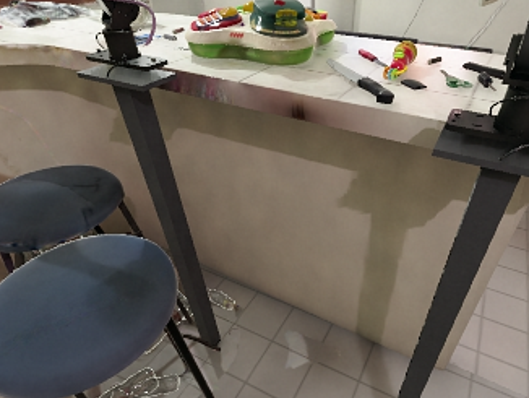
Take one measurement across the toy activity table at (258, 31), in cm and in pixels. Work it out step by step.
Real size: about 43.2 cm
Edges: (187, 31), (333, 31)
Size in the image = 333 - 187 = 146 px
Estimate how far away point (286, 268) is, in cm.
157.3
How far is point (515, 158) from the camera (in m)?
0.523
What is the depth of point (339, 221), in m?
1.249
